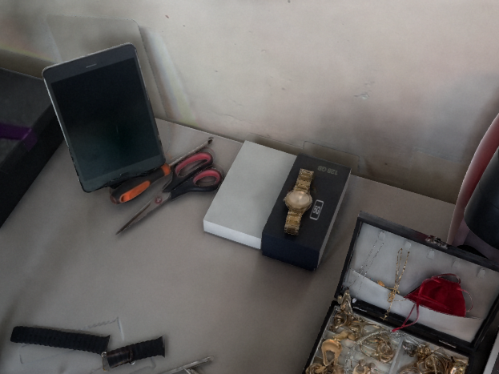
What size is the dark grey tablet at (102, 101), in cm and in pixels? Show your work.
Real span: about 20.2 cm
Edges: (86, 54), (127, 176)
Span in pixels = sqrt((127 - 86)^2 + (176 - 54)^2) = 129 px
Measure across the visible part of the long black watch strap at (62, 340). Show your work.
Real span: about 13.3 cm
Edges: (11, 335), (108, 345)
Span in pixels = sqrt((108 - 11)^2 + (345 - 335)^2) = 98 px
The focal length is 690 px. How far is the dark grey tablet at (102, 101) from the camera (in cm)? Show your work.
Distance = focal length * real span / span in pixels = 690 * 20.2 / 129 = 108.0 cm
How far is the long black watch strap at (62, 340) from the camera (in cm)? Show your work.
Distance = focal length * real span / span in pixels = 690 * 13.3 / 98 = 93.6 cm
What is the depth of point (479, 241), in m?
1.02
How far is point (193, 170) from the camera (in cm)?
113.3
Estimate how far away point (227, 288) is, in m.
1.00
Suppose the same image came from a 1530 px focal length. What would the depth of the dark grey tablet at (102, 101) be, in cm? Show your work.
Distance = focal length * real span / span in pixels = 1530 * 20.2 / 129 = 239.6 cm
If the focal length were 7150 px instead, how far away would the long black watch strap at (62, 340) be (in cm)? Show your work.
Distance = focal length * real span / span in pixels = 7150 * 13.3 / 98 = 970.4 cm
